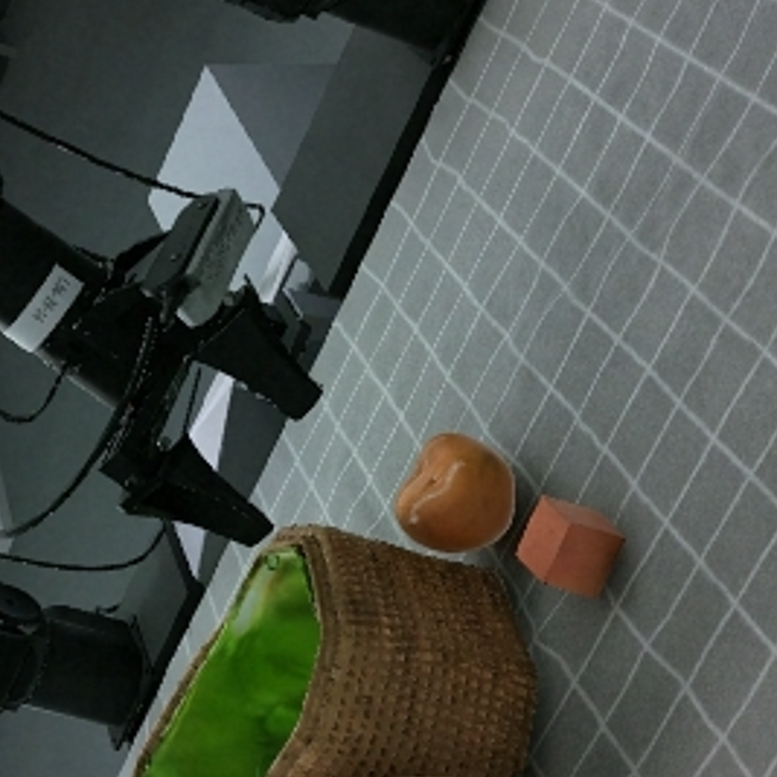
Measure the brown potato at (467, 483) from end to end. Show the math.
True span ≈ 6.6 cm
Edge pixels: (433, 549), (488, 445)
Apparent span = sqrt((488 - 433)^2 + (549 - 445)^2) = 118 px
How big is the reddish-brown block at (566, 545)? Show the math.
True span ≈ 4.8 cm
Edge pixels: (527, 526), (612, 567)
Apparent span = sqrt((612 - 527)^2 + (567 - 526)^2) = 94 px
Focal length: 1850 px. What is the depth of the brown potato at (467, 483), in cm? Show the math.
Distance = focal length * true span / apparent span = 1850 * 6.6 / 118 = 103.5 cm
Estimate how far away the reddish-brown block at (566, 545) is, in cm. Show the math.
Distance = focal length * true span / apparent span = 1850 * 4.8 / 94 = 94.5 cm
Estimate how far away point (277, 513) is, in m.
1.35
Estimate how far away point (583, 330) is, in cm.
102.5
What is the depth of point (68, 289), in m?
0.92
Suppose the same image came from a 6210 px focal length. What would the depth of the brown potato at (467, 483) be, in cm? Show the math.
Distance = focal length * true span / apparent span = 6210 * 6.6 / 118 = 347.3 cm
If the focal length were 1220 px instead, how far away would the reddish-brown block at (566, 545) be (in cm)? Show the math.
Distance = focal length * true span / apparent span = 1220 * 4.8 / 94 = 62.3 cm
